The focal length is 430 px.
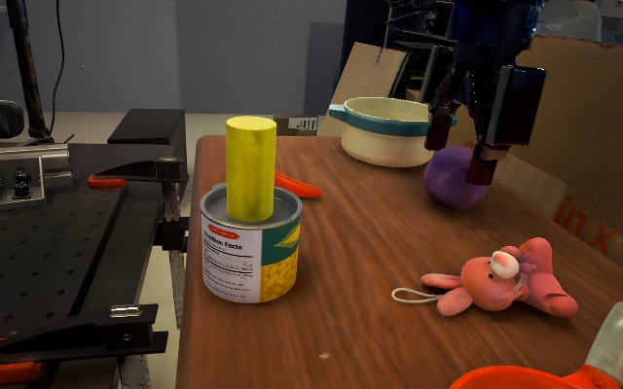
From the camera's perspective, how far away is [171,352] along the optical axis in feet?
3.962

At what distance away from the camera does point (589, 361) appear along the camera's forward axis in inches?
7.97

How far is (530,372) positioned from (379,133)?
1.102 ft

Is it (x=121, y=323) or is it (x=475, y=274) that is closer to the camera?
(x=121, y=323)

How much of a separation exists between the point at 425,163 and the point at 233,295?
1.153 ft

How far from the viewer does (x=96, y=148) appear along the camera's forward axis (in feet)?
2.040

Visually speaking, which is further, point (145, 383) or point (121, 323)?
point (145, 383)

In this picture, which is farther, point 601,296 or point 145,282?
point 145,282

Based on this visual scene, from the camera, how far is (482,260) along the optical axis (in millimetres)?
289

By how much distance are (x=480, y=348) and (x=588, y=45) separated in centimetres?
35.7

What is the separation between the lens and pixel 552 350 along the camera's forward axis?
255mm

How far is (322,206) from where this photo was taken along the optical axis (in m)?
0.406

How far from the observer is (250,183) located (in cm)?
25.3

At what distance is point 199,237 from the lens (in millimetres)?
338

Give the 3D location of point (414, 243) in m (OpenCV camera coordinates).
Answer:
(0.086, 0.041, 0.357)

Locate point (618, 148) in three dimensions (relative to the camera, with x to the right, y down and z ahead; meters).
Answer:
(0.282, -0.042, 0.391)

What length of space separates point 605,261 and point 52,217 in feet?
1.652
